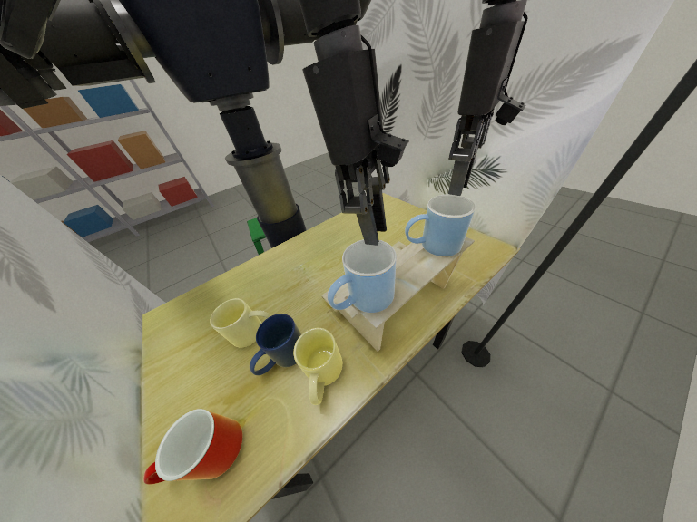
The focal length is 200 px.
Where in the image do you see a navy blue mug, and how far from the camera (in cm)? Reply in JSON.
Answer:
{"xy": [277, 343], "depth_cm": 48.9}

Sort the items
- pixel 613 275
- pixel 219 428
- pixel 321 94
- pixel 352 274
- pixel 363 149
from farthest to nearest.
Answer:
pixel 613 275, pixel 219 428, pixel 352 274, pixel 363 149, pixel 321 94

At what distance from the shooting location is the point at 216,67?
1.598 ft

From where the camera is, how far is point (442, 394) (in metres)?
0.997

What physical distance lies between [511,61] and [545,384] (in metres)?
1.329

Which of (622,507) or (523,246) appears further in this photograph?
(523,246)

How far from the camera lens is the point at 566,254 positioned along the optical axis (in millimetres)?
1521

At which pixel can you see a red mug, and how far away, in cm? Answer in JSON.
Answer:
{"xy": [195, 457], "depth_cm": 35.4}

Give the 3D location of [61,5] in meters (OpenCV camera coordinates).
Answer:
(-0.515, -0.458, 0.367)

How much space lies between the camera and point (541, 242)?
1635mm

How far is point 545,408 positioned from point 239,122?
5.380 ft

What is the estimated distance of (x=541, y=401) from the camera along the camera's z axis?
0.936 meters

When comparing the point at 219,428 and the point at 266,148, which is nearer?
the point at 219,428

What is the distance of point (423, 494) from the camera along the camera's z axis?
78.1cm

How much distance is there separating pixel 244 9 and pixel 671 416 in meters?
2.037

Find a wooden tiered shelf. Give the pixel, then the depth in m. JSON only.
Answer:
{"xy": [412, 258], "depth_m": 0.422}

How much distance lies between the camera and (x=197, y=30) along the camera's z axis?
44.2cm

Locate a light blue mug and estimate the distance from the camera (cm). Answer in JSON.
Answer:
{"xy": [373, 263], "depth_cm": 36.5}

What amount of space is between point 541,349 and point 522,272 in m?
0.573

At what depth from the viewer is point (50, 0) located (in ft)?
0.595

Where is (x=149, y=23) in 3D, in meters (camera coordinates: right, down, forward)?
(-0.400, -0.478, 0.411)

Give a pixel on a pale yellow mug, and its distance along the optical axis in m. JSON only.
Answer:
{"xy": [318, 351], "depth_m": 0.465}
